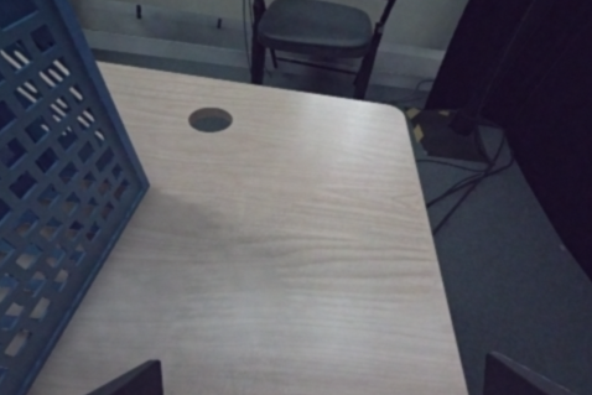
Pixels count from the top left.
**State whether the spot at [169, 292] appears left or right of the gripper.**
left

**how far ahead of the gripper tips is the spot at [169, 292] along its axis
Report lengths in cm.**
14 centimeters

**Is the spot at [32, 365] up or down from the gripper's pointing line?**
down

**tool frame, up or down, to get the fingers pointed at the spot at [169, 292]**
down

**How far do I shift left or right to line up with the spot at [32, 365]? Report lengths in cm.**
18 centimeters left

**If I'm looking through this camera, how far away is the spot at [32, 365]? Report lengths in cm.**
18 centimeters

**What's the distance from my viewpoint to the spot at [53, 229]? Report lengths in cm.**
25 centimeters

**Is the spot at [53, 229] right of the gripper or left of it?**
left

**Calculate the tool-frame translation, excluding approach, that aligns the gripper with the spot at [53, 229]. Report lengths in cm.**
22 centimeters left, 2 centimeters down

